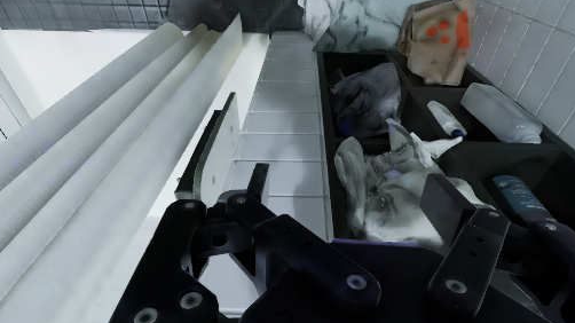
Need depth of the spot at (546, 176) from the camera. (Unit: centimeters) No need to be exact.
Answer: 53
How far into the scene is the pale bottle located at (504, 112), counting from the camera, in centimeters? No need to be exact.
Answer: 57
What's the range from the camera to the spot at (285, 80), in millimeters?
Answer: 667
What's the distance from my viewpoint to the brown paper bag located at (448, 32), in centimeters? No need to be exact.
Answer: 73
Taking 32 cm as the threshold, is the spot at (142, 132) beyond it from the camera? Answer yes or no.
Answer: yes
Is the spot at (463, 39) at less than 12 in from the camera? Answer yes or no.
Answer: no
